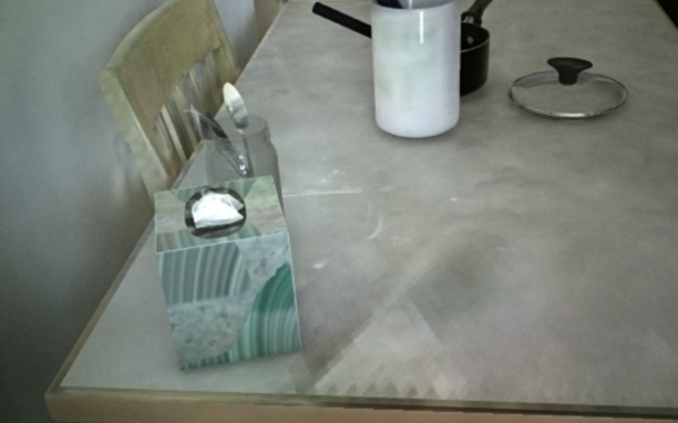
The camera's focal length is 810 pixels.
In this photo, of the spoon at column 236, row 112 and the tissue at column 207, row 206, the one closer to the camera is the tissue.
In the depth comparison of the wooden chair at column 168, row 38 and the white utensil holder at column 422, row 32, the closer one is the white utensil holder.
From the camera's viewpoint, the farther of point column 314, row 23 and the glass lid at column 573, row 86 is point column 314, row 23.
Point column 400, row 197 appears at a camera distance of 98.6 cm.
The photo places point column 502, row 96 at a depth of 123.3 cm.
